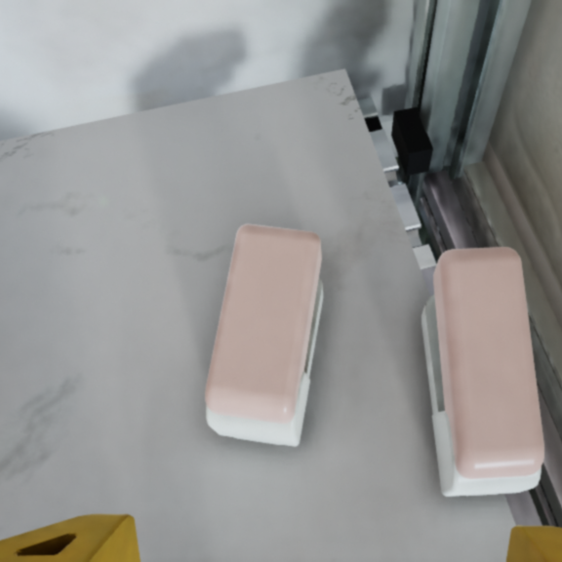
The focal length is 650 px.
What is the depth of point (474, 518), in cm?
19.3
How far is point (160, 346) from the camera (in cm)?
22.0
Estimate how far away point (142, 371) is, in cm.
21.6
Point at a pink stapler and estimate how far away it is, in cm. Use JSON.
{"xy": [286, 323], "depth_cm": 18.1}
